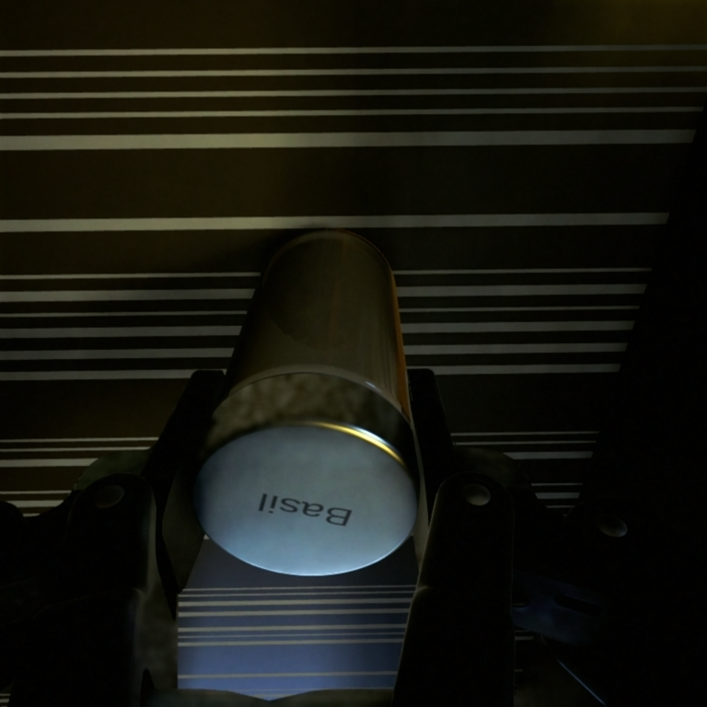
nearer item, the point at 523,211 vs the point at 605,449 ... The point at 523,211.
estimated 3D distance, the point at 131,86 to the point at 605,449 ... 20.4cm.
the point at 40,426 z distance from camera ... 20.5cm.
